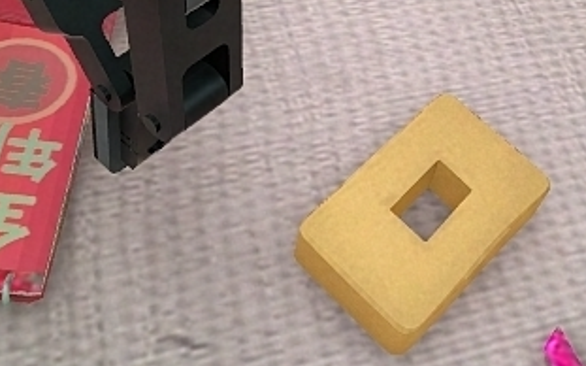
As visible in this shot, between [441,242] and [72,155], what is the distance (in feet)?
0.576

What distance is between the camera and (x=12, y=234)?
1.435ft

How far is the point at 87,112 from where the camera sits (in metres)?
0.476

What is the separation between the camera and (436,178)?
47.2 cm

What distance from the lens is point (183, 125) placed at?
9.34 inches

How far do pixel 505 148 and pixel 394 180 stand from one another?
6.2 centimetres

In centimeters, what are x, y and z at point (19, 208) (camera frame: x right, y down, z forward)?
(-12.0, 1.1, 44.4)

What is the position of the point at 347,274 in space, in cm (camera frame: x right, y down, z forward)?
(2.4, 4.0, 42.4)

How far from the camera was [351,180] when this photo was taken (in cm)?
44.8

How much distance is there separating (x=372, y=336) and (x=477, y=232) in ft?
0.222

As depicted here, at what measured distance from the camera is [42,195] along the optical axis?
44.8 cm

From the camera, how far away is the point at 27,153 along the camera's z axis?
45.8cm

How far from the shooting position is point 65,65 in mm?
484
